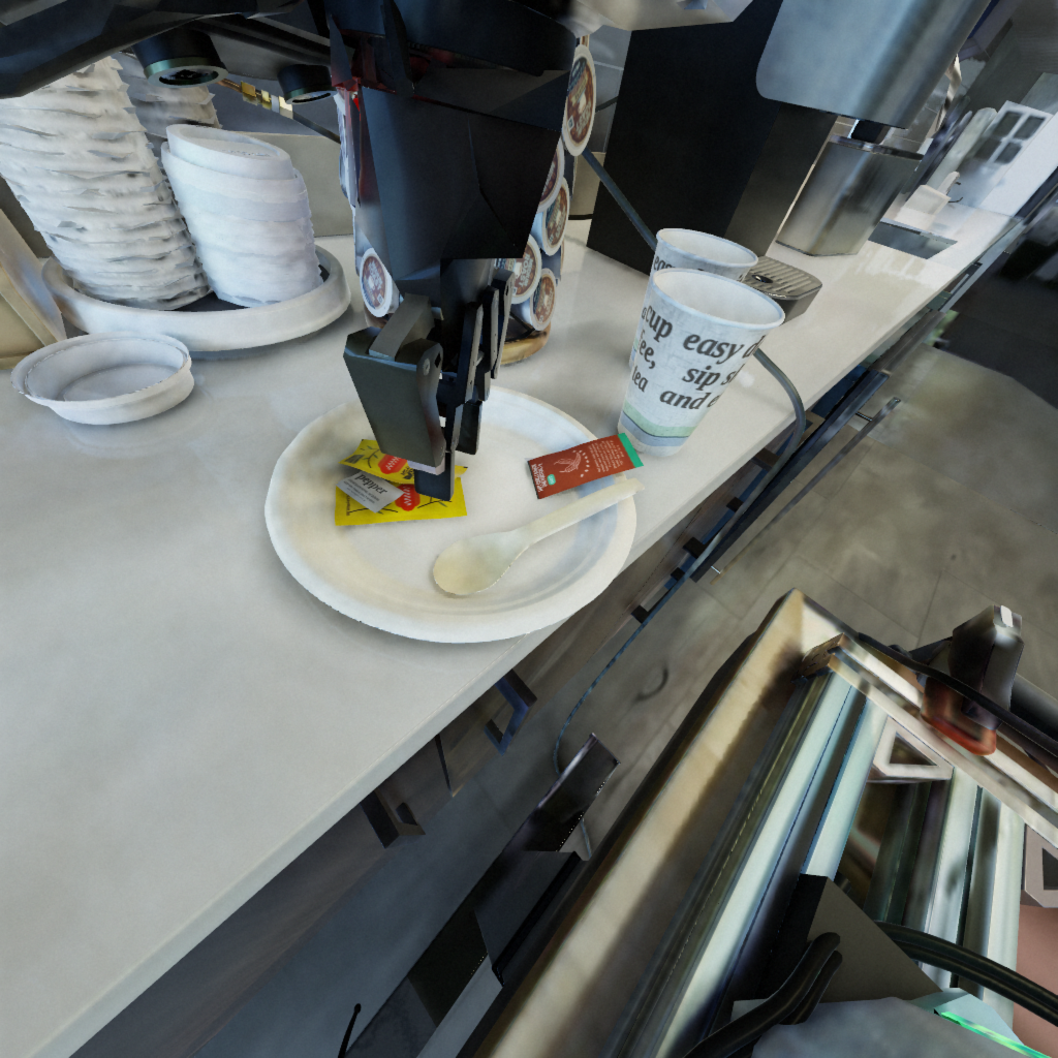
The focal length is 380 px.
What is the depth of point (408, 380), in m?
0.129
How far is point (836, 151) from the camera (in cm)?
77.3
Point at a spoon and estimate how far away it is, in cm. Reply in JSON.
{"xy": [485, 560], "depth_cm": 22.4}
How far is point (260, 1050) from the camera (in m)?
0.612
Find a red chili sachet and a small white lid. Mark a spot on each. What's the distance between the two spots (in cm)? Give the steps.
Red chili sachet: pixel (581, 461), depth ≈ 26.9 cm
Small white lid: pixel (112, 370), depth ≈ 28.5 cm
Gap across the image ≈ 35.8 cm
Depth gap = 28.5 − 26.9 = 1.6 cm
Distance = √(gap across the image² + depth gap²) = √(35.8² + 1.6²) = 35.8 cm
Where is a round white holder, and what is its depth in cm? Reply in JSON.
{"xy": [263, 328], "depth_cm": 31.4}
